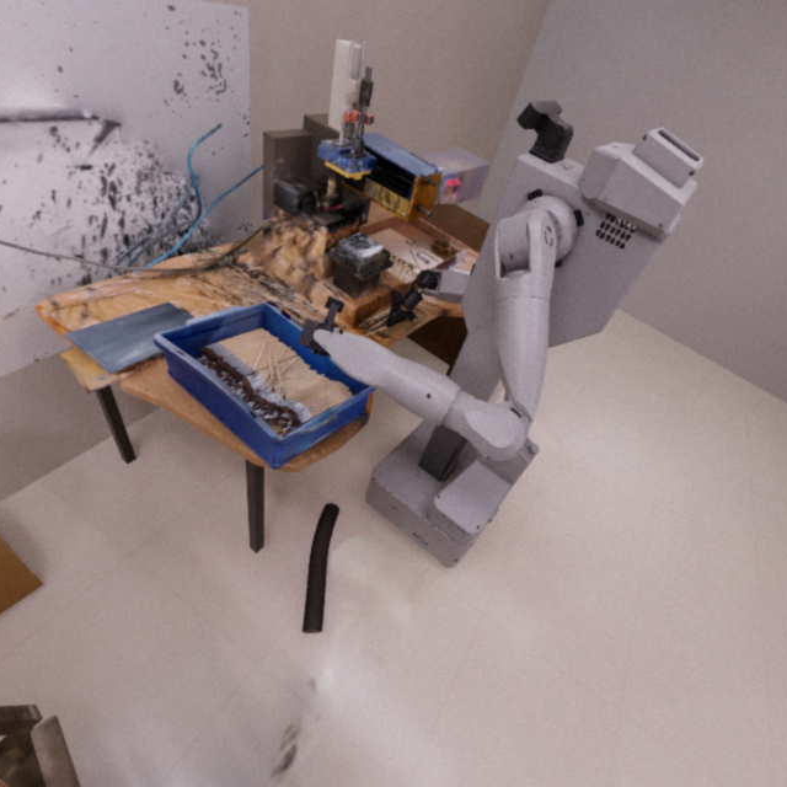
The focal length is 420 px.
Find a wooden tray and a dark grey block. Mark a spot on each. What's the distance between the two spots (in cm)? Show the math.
Wooden tray: pixel (428, 231), depth ≈ 217.3 cm
Dark grey block: pixel (363, 256), depth ≈ 137.8 cm
Difference across the image ≈ 43.9 cm
Depth difference = 217.3 − 137.8 = 79.5 cm
Total distance = √(difference across the image² + depth difference²) = √(43.9² + 79.5²) = 90.8 cm
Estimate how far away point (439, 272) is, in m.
1.536
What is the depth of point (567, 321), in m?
1.106
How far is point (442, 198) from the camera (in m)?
1.516
